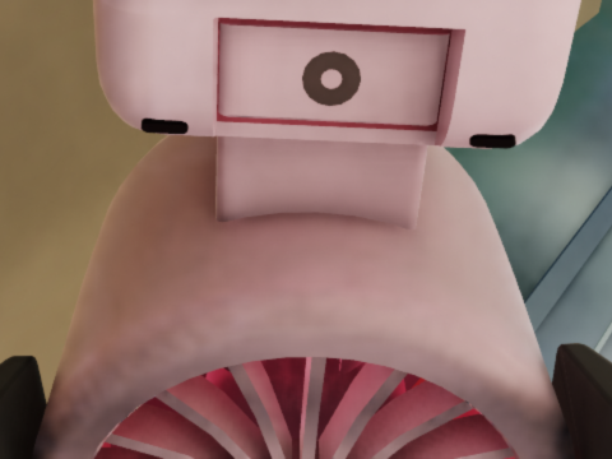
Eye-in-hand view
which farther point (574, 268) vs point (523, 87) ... Point (574, 268)
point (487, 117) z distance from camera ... 9.0 cm
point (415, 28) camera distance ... 9.0 cm
